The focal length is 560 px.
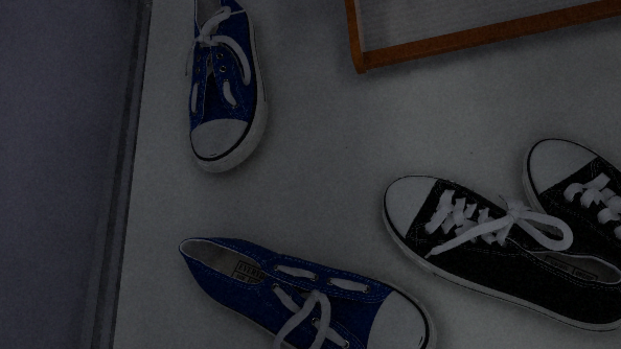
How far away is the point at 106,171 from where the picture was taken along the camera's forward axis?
78.0cm

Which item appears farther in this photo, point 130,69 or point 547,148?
point 130,69

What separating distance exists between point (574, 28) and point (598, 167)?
0.207 meters

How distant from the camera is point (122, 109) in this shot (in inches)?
32.37

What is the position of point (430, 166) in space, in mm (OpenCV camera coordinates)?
(131, -8, 599)

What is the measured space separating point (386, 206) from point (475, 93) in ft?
0.580

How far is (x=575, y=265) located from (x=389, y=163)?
224mm

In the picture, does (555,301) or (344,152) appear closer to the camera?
(555,301)

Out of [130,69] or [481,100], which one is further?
[130,69]

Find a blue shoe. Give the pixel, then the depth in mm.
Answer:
[228, 49], 684 mm

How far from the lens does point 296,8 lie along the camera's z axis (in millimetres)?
762

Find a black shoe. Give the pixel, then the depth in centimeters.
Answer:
[474, 242], 48.2 centimeters

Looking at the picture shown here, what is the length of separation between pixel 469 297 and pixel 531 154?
15.1 centimetres

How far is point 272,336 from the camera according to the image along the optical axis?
0.575 metres

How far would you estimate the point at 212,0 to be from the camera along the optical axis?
0.752 metres

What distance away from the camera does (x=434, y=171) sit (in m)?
0.595

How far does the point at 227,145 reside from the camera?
646 mm

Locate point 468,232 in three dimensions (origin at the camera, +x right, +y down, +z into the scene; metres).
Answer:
(0.133, 0.049, 0.460)

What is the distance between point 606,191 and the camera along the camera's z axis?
0.478 meters
